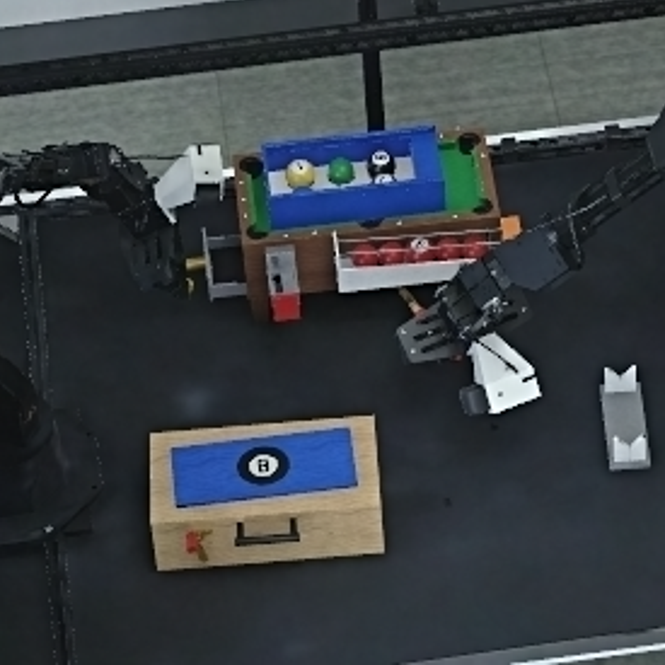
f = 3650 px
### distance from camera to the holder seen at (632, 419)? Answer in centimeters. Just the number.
400

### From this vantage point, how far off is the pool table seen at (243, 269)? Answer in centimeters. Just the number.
414

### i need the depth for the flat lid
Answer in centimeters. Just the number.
389

